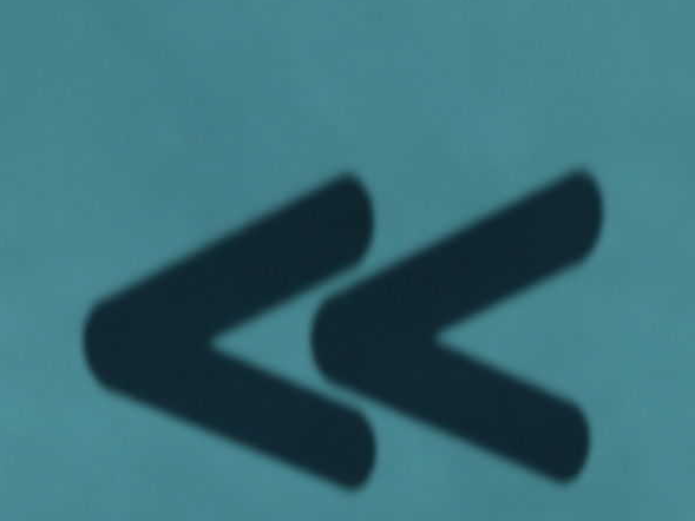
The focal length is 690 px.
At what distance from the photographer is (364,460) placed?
8.2 cm

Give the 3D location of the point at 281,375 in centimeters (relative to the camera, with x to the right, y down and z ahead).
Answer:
(-0.8, 1.3, 7.9)

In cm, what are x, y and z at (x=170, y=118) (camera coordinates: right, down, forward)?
(-1.9, -1.5, 7.3)

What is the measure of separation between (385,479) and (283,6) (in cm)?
5.4

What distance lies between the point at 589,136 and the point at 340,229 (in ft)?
0.094

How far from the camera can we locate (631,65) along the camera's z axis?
7.3 cm

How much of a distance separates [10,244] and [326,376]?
3.7 cm

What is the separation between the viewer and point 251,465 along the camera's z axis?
0.267ft

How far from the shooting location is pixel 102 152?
0.073 metres

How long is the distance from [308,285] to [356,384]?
1.3 centimetres

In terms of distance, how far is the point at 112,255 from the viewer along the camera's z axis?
0.076 meters

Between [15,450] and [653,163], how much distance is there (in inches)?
3.09

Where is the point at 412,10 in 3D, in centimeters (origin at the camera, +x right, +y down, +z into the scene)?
(0.7, -2.6, 7.1)

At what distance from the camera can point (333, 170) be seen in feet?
0.244

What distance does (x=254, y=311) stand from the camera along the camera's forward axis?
77mm

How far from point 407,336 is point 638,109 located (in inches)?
1.38

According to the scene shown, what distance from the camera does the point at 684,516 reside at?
8.4cm

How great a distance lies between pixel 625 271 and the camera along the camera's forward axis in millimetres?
78
